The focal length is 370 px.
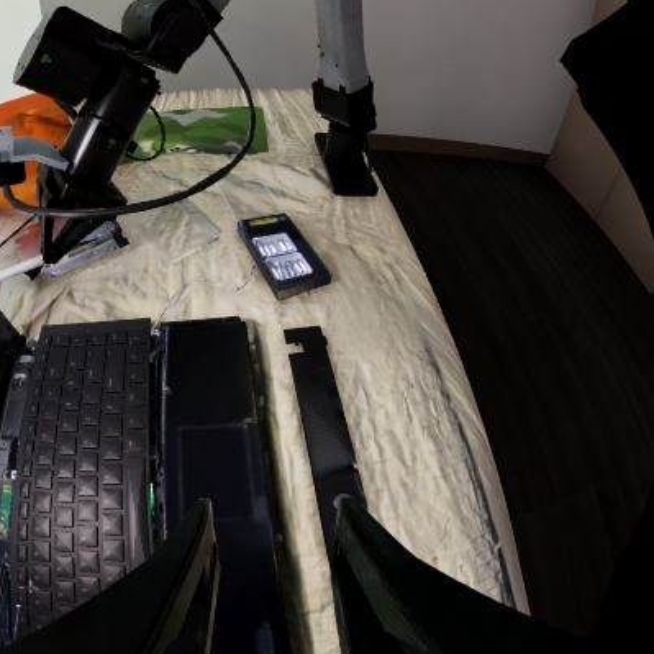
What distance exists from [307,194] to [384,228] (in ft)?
0.408

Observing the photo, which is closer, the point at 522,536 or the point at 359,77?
the point at 359,77

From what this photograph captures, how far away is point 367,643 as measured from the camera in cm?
7.0

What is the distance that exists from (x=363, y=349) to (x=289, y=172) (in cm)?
32.7

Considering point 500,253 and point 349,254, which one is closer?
point 349,254

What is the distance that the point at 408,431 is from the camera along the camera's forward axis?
0.324 m

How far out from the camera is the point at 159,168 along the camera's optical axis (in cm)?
51.6

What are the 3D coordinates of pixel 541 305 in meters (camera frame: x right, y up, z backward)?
(0.734, 0.039, -1.138)

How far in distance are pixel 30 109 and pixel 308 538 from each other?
784 millimetres

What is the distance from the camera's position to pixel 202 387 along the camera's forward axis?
0.979 feet

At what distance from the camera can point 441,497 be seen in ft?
0.953

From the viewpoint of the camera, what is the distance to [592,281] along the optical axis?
4.146 feet

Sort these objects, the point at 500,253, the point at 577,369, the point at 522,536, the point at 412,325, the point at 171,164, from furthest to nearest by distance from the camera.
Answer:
the point at 500,253 > the point at 577,369 > the point at 522,536 > the point at 171,164 > the point at 412,325

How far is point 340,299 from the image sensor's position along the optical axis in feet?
1.325

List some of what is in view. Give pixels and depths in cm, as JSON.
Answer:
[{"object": "black speaker cover strip", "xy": [322, 408], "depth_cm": 32.2}, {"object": "black bit case", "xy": [290, 266], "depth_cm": 39.6}, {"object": "black keyboard", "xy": [90, 445], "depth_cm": 24.6}]

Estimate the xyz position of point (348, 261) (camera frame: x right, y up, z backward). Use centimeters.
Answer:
(2.6, 7.7, -44.2)

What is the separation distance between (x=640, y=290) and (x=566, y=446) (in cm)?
98.4

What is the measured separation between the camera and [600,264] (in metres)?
1.342
